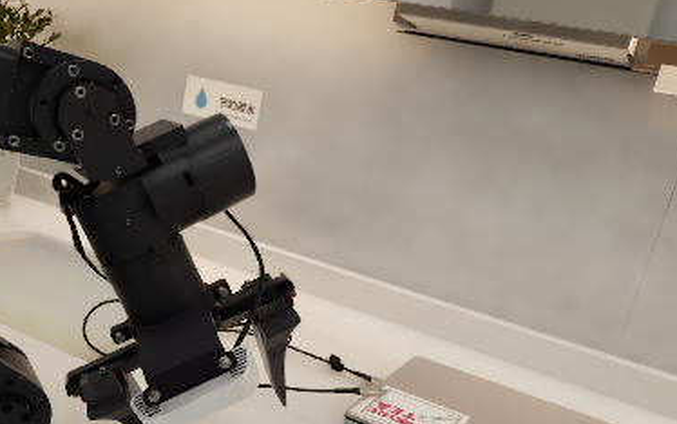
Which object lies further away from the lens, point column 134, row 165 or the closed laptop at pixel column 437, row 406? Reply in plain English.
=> Seen from the camera, of point column 134, row 165 and the closed laptop at pixel column 437, row 406 the further one is the closed laptop at pixel column 437, row 406.
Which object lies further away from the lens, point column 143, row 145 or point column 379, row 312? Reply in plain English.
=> Seen from the camera, of point column 143, row 145 and point column 379, row 312 the further one is point column 379, row 312.
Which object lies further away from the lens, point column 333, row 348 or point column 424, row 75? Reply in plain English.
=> Seen from the camera, of point column 333, row 348 and point column 424, row 75 the further one is point column 424, row 75.
